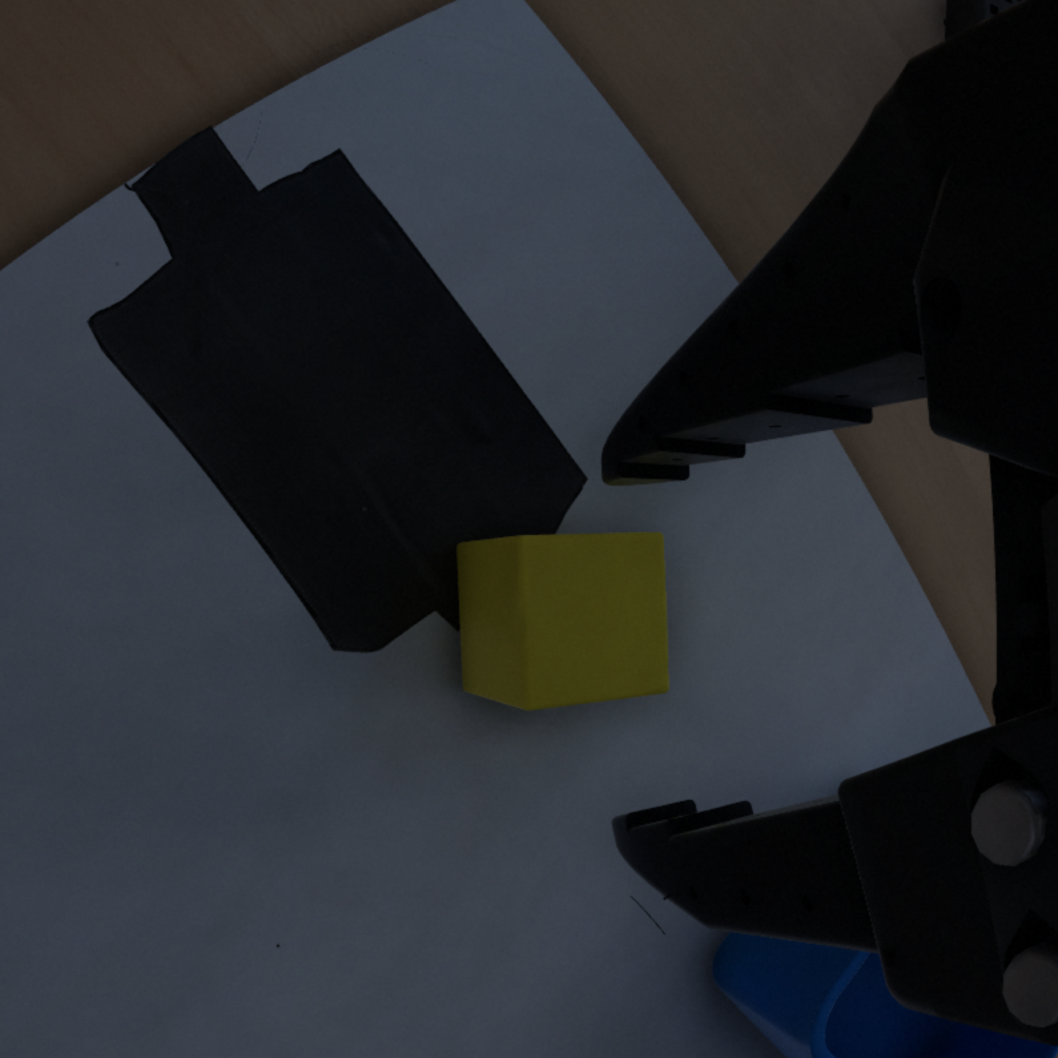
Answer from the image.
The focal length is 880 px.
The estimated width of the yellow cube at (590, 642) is 3.3cm.
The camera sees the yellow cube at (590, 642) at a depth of 12.7cm.
